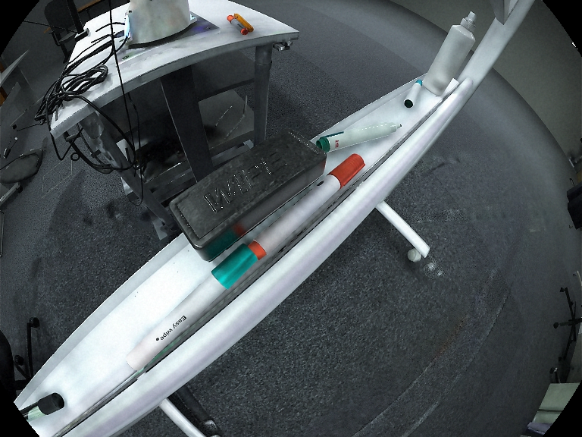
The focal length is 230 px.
What's the range from the camera to the white marker at x=139, y=359? Measure in cm. A rough figure will do.
Roughly 12 cm.
Work out which of the black whiteboard eraser at x=236, y=199 and the white spray bottle at x=435, y=83 is closer to the camera.
The black whiteboard eraser.
Tell me the distance between the camera and point x=285, y=185. Measure in cm. A rough figure will do.
Roughly 16 cm.
Checking: how far is point x=308, y=102 from my camera right now? Measure in cm. A rough figure will do.
Roughly 141 cm.
Depth check: is point x=194, y=375 in front of point x=173, y=38 from the camera's point of view? Answer yes or no.
Yes.
which one is more distant point x=186, y=192 or point x=320, y=121
Point x=320, y=121.
Distance of point x=284, y=433 from the lens? Measure in cm. A rough figure will do.
Roughly 65 cm.
